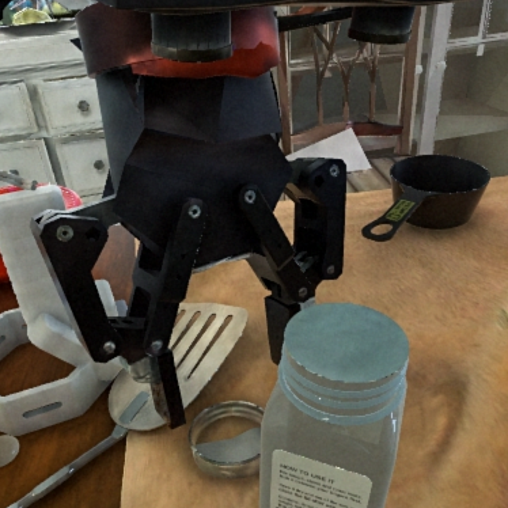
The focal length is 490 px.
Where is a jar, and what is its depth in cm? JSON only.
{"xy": [309, 476], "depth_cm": 15.7}
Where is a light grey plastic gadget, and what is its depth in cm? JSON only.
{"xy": [42, 326], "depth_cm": 26.5}
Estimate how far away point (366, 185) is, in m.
1.343
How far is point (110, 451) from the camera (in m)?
0.263
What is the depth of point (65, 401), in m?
0.276
